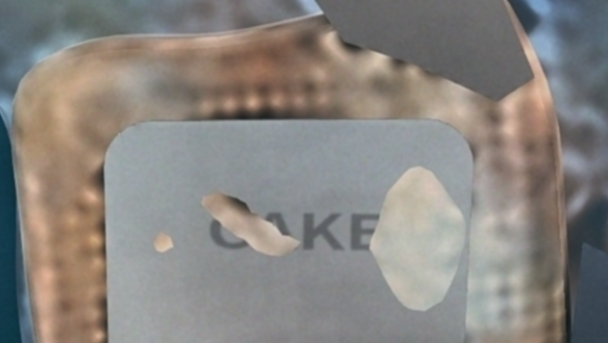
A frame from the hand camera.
Tell me how far into the scene the spot at pixel 196,46 sits, measured from the camera. [inches]
=> From the viewpoint of this photo, the spot at pixel 196,46 is 5.6in away.
The spot at pixel 218,76 is how far from the spot at pixel 448,207 in inches?
=> The distance from the spot at pixel 448,207 to the spot at pixel 218,76 is 1.3in.
I need the actual distance from the spot at pixel 281,96 to the spot at pixel 526,306, not the on-screen one. [inches]
=> The distance of the spot at pixel 281,96 from the spot at pixel 526,306 is about 1.6in.
Distance of the spot at pixel 448,207 from the lens in inches?
=> The camera's distance to the spot at pixel 448,207 comes out to 5.5in.
What is the true 3D distance from the spot at pixel 568,312 to the spot at pixel 426,284 in inches?
=> The distance from the spot at pixel 568,312 to the spot at pixel 426,284 is 0.8in.
